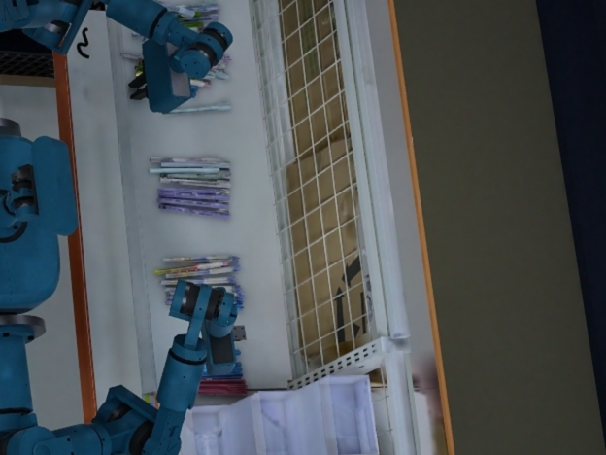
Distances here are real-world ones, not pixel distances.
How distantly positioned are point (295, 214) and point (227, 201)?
0.448ft

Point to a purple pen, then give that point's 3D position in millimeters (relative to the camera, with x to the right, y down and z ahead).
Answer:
(161, 190), at (-274, -73, 4305)

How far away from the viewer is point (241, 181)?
440.2 centimetres

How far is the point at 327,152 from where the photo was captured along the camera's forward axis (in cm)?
425.9

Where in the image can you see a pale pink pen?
(191, 159)

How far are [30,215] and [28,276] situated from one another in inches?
5.78

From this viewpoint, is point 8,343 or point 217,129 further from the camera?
point 217,129

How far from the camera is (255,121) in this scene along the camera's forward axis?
4.458 metres

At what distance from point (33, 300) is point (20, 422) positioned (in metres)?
0.197

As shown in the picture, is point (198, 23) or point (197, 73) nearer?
point (197, 73)

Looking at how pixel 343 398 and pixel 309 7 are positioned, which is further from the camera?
pixel 309 7

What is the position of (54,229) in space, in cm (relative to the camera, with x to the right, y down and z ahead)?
(-38.5, 0.4, 343.9)

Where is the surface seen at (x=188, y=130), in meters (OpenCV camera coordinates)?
(-0.226, -0.191, 4.381)

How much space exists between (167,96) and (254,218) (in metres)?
0.340

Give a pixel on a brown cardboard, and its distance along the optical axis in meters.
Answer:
(353, 272), 4.154 meters

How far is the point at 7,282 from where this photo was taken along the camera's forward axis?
3.567 metres

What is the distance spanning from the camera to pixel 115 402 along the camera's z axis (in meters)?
3.936

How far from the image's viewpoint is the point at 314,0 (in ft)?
14.229

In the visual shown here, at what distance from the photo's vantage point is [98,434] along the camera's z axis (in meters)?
3.811

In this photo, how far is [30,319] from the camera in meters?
3.597
